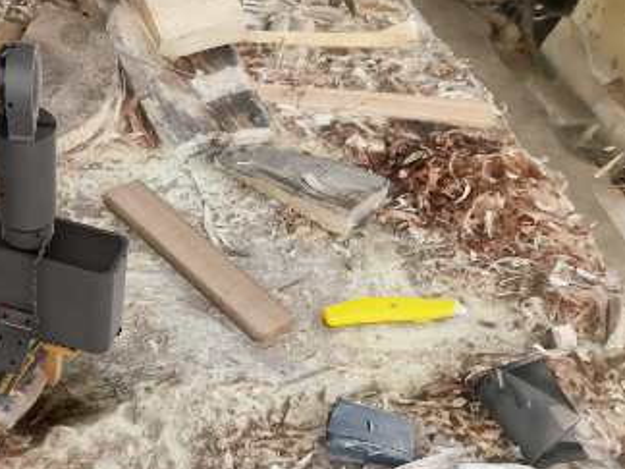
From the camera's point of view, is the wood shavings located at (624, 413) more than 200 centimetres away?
No.
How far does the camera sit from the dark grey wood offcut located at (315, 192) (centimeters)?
114.7
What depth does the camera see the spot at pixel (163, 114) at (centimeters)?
119.6
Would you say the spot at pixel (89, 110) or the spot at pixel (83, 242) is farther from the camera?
spot at pixel (89, 110)
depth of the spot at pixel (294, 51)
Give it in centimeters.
134.2
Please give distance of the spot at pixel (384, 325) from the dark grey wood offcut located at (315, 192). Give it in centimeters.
18.2
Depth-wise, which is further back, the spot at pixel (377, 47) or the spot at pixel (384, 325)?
spot at pixel (377, 47)
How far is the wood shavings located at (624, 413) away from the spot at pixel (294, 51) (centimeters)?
61.3
